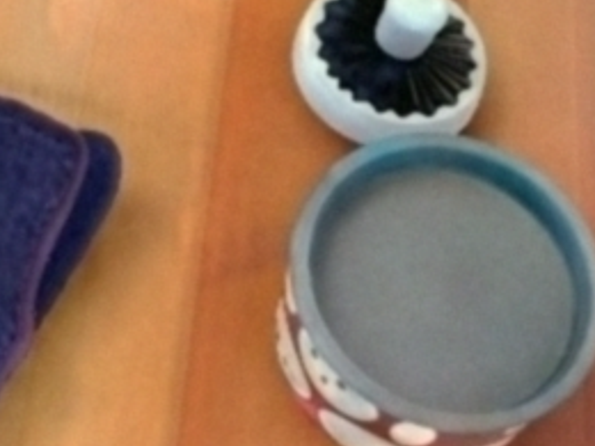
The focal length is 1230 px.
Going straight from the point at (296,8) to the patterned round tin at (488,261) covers 9.1 centimeters.
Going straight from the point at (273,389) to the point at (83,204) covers 5.4 centimeters.
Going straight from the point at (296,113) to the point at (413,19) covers 3.7 centimeters.
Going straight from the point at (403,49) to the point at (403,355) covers 7.9 centimeters.
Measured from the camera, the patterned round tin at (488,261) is 25.1 centimeters away.
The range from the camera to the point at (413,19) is 27.3 centimeters.
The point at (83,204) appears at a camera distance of 25.9 centimeters.
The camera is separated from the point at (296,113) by 29.2 centimeters.
